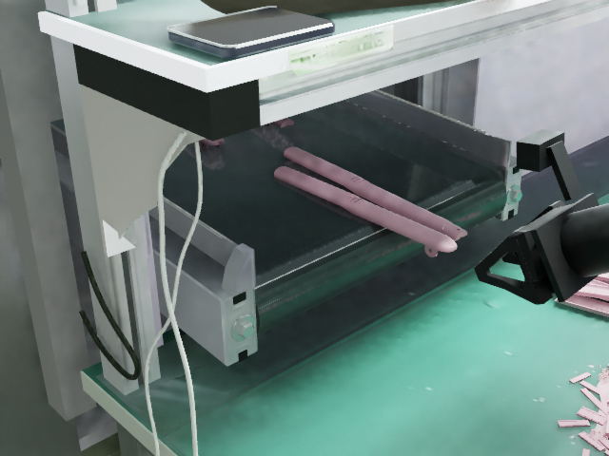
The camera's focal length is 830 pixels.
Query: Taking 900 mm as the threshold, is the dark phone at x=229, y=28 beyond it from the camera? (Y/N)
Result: N.
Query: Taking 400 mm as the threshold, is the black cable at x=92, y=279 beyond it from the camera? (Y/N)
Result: Y.
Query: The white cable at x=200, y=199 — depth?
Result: Measured from the camera, the white cable at x=200, y=199 is 626 mm away.
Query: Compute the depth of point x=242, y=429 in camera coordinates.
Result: The distance from the camera to point x=242, y=429 is 813 mm.
